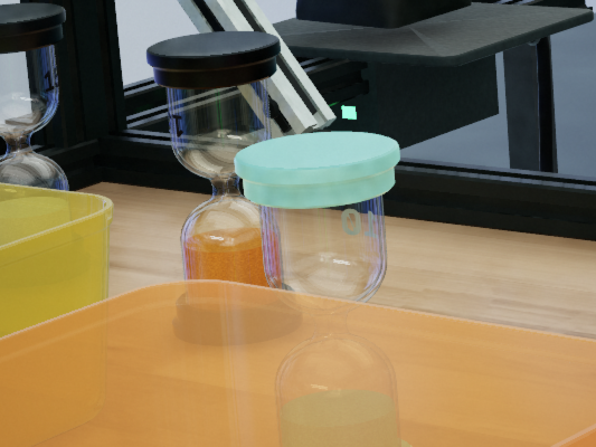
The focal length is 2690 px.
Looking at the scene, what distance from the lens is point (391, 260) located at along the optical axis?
1012 mm

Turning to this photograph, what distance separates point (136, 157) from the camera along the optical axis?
115.9 centimetres

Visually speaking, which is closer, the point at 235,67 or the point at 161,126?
the point at 235,67

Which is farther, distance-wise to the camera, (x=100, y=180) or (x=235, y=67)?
(x=100, y=180)

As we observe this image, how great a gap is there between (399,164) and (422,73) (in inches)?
10.36

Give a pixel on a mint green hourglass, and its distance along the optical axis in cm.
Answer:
[296, 176], 72.5 cm

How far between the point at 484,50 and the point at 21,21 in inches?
13.66

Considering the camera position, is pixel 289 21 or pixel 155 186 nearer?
pixel 155 186

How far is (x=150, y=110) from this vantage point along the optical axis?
122.2cm

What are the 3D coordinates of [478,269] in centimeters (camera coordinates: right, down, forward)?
(6.6, 1.7, 99.1)

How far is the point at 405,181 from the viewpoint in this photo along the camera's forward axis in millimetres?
1067

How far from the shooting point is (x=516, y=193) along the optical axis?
3.388ft

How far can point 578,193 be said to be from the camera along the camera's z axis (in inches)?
39.91

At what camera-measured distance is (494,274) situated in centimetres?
98.3

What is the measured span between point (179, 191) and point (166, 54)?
24.9cm

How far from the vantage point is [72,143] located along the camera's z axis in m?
1.159

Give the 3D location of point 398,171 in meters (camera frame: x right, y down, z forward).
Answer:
(0.040, -0.021, 1.068)

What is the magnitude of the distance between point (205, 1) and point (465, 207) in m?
0.146
